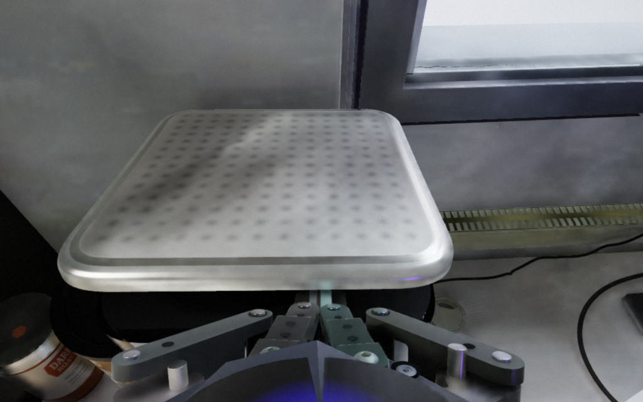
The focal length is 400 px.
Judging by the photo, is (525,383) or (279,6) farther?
(525,383)

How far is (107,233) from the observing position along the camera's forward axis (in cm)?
20.2

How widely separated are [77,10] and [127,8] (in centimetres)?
4.3

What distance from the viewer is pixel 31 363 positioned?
429 mm

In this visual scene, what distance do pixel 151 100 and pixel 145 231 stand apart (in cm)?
25.5

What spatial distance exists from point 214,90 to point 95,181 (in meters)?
0.213

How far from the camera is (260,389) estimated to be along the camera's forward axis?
6.0 centimetres

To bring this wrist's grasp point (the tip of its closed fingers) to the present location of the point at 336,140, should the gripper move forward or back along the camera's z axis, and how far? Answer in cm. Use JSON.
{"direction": "forward", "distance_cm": 8.7}

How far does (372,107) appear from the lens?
548 mm

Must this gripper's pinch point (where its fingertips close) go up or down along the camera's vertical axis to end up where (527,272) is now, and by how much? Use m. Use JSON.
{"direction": "down", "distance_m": 0.095}

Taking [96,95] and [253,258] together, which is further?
[96,95]

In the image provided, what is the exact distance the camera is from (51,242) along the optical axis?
1.908ft

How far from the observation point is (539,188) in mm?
703

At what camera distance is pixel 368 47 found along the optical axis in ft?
1.581

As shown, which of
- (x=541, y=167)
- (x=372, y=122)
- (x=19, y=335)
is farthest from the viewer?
(x=541, y=167)

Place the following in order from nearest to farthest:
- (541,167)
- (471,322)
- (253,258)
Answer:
(253,258) < (541,167) < (471,322)

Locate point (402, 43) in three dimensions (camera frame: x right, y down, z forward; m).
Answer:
(0.098, -0.191, 0.481)

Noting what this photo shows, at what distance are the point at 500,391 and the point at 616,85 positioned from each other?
1.960ft

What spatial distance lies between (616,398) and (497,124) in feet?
1.634

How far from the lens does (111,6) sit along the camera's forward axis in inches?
13.35

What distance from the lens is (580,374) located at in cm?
67.8

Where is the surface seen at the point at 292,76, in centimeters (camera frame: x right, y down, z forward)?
(-3.0, -12.5, 40.0)

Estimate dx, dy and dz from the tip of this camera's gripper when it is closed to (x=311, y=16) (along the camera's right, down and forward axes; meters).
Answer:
(-0.009, -0.217, 0.150)

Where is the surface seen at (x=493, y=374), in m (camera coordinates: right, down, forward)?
(0.050, 0.050, 0.115)

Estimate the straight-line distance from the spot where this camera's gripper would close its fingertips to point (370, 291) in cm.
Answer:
4.6

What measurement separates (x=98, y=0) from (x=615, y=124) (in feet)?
2.267

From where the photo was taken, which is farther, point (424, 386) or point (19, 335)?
point (19, 335)
